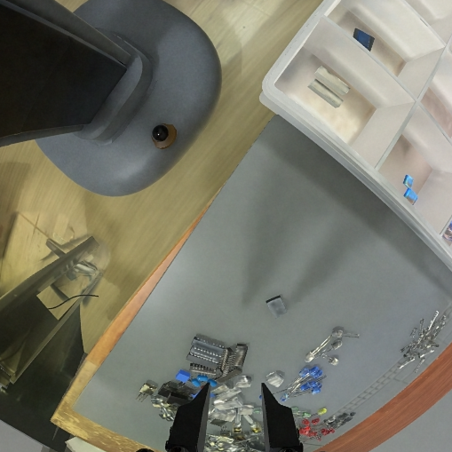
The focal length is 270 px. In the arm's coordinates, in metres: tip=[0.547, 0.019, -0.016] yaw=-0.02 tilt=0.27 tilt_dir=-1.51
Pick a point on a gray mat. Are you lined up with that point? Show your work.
Gray mat: at (348, 279)
Spot straight below the gripper: (235, 334)
Gap right in the image ≈ 0.081 m
Gap up in the image ≈ 0.046 m
Image right, in the arm's axes = (cos(yaw), sin(yaw)) = (cos(-0.02), sin(-0.02)) = (1.000, -0.020)
Image up, in the arm's axes = (-sin(yaw), cos(yaw)) = (0.020, 1.000)
Move = gap right × image right + gap up × image up = 0.081 × (1.000, -0.020) + 0.046 × (0.020, 1.000) = (0.082, 0.044) m
Target = tip + move = (0.547, 0.019) + (0.082, 0.044) = (0.629, 0.063) m
Length of the move = √(0.082² + 0.044²) = 0.093 m
Lined up (within 0.02 m)? 0.093 ≥ 0.02, so no
